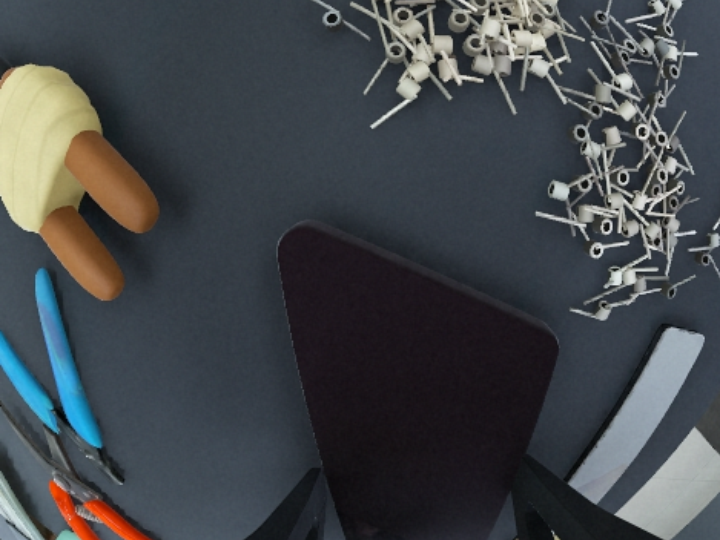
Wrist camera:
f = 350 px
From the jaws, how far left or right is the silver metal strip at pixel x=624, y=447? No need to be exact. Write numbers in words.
Eight centimetres to the right
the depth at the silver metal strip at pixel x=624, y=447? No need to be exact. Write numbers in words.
Ten centimetres
